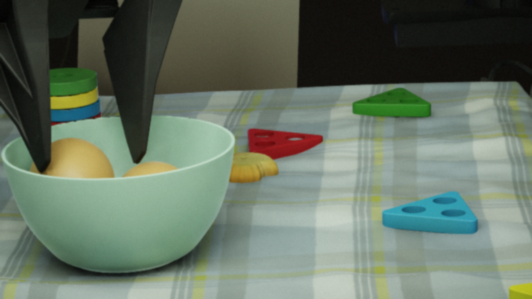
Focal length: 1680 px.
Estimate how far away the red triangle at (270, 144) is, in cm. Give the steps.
Actual span ~ 3.9 cm
Edges: (248, 142), (310, 148)
Span in the image = sqrt((310 - 248)**2 + (148 - 142)**2) = 62 px
Distance from the camera = focal length * actual span / span in the image = 1680 * 3.9 / 62 = 105.7 cm
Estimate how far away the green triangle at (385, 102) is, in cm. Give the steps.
Actual span ~ 5.1 cm
Edges: (352, 102), (429, 102)
Span in the image = 429 - 352 = 77 px
Distance from the camera = focal length * actual span / span in the image = 1680 * 5.1 / 77 = 111.3 cm
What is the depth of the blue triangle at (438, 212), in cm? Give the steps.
Actual span ~ 4.7 cm
Edges: (382, 212), (472, 212)
Span in the image = 472 - 382 = 90 px
Distance from the camera = focal length * actual span / span in the image = 1680 * 4.7 / 90 = 87.7 cm
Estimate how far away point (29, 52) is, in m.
0.812
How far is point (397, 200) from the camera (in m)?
0.926
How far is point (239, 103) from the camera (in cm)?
116.1
